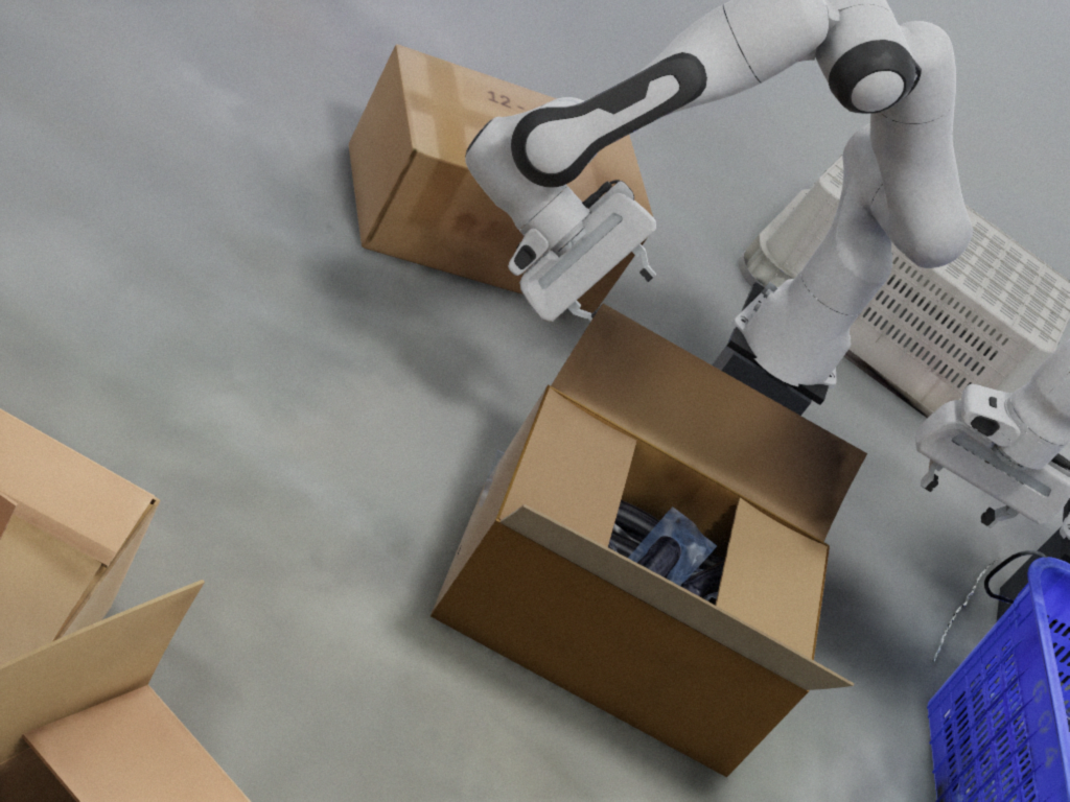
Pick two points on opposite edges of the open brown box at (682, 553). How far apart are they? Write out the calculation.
Real span ≈ 46.1 cm
Edges: (504, 452), (818, 631)
Span in the image = sqrt((818 - 504)^2 + (631 - 452)^2) = 361 px
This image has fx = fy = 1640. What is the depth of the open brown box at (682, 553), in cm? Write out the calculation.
Distance = focal length * real span / span in the image = 1640 * 46.1 / 361 = 209.4 cm
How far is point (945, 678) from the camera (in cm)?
249.0
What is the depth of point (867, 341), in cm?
302.8
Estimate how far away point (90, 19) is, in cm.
267.3
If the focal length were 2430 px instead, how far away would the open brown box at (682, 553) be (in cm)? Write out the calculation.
Distance = focal length * real span / span in the image = 2430 * 46.1 / 361 = 310.3 cm
